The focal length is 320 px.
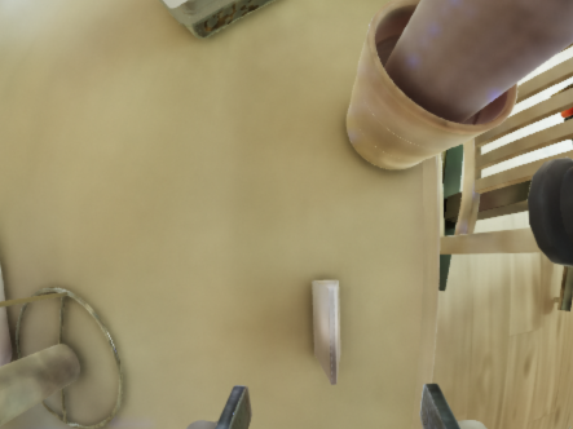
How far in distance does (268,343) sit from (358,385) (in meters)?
0.094

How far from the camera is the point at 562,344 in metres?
0.941

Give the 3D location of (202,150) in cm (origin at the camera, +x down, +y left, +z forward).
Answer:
(-6.0, 7.9, 29.0)

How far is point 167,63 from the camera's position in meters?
0.304

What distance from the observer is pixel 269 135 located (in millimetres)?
291

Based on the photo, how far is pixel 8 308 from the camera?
0.272 m

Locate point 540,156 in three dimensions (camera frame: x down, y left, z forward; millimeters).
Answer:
(-278, -1067, 1050)

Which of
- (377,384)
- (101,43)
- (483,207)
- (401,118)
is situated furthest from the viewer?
(483,207)

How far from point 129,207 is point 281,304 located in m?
0.170

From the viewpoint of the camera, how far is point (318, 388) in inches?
10.28

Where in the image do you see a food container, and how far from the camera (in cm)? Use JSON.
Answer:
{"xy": [195, 29], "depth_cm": 28.8}

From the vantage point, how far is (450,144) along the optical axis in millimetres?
183

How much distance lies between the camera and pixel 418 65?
0.490ft

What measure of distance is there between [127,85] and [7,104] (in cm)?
21.2

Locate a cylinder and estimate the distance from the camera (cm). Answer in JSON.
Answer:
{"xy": [18, 392], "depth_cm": 16.4}

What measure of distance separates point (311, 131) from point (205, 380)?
252 millimetres

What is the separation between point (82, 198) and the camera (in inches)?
11.26

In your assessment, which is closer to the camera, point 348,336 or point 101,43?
point 348,336

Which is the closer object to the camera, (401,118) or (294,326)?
(401,118)

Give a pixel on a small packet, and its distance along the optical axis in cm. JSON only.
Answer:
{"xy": [325, 315], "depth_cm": 21.3}
